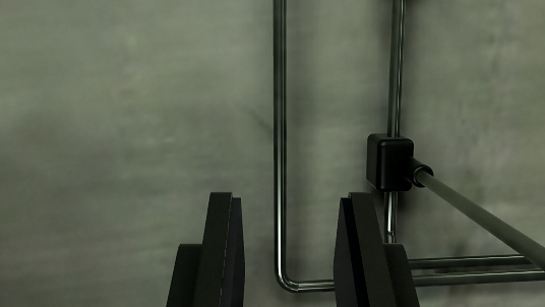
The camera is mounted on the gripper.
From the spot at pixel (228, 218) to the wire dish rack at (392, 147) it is 6 cm.
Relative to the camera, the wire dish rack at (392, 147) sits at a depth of 14 cm.
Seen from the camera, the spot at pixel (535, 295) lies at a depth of 18 cm.
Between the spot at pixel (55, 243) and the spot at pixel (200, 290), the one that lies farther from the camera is the spot at pixel (55, 243).
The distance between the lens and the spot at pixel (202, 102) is 15 cm.
